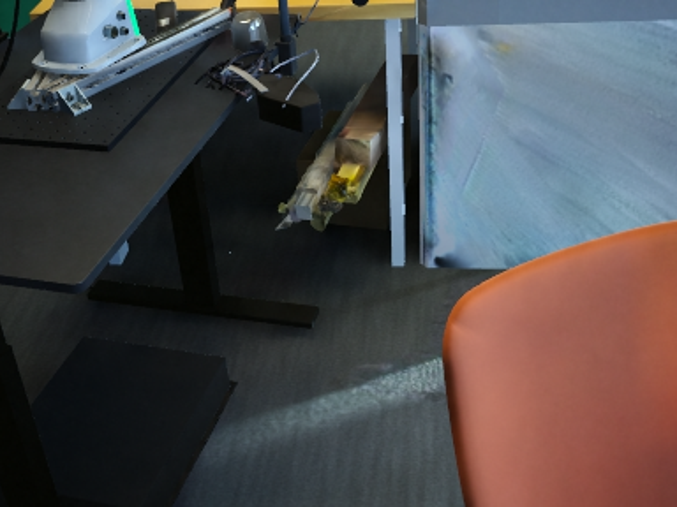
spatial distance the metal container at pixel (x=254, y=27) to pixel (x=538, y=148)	83 centimetres
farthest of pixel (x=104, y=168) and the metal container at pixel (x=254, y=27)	The metal container at pixel (x=254, y=27)
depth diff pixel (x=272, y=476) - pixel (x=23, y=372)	-32 centimetres
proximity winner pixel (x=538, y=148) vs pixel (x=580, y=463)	Pixel (x=580, y=463)
